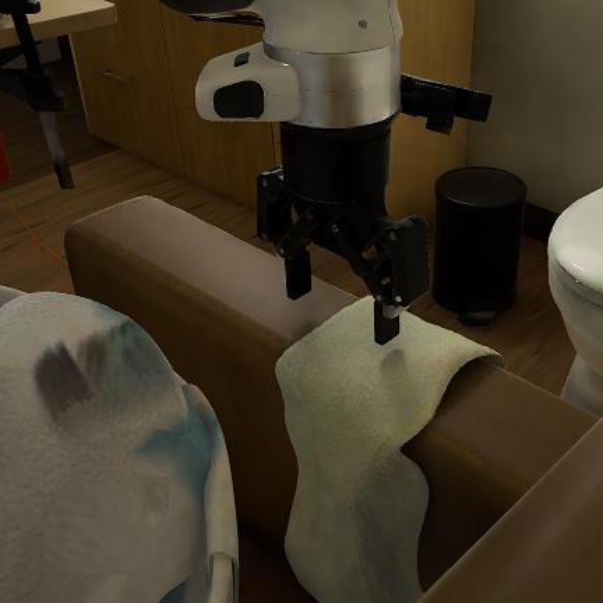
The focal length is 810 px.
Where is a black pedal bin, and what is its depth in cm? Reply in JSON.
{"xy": [492, 228], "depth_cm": 174.6}
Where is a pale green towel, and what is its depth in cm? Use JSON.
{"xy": [365, 522], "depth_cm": 58.5}
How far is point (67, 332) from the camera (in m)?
0.383
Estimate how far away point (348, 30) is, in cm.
47.3
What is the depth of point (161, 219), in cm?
79.6
